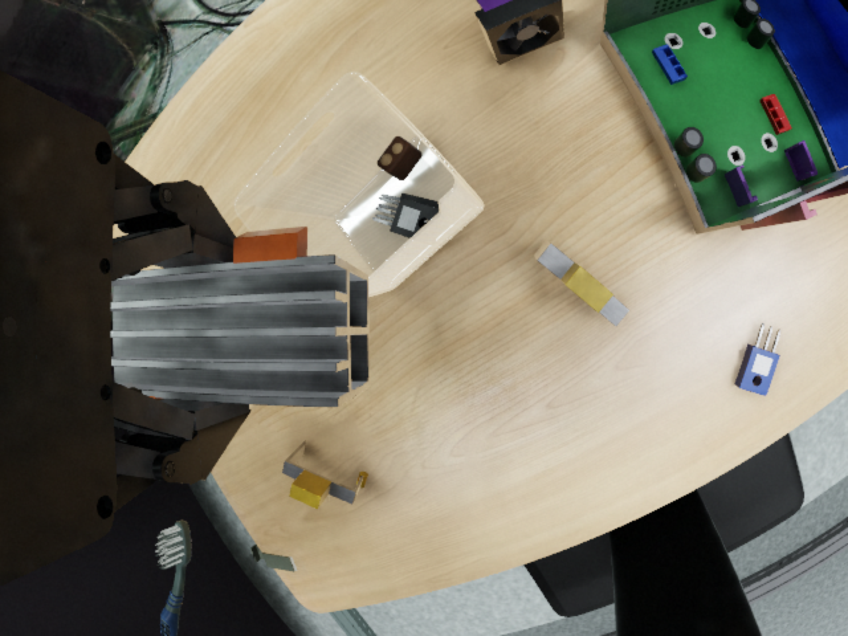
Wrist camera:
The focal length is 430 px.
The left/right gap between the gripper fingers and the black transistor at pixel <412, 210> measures 6.0 cm to the right.
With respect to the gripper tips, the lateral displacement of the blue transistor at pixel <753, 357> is 30.6 cm to the right.
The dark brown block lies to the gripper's right.
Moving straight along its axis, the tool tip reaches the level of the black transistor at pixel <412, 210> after 14.4 cm.
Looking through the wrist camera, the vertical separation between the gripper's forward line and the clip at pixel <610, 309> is 1.5 cm up.
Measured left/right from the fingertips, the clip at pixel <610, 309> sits 18.8 cm to the right.
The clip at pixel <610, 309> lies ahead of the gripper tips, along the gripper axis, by 11.6 cm.
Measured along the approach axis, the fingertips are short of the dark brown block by 13.8 cm.
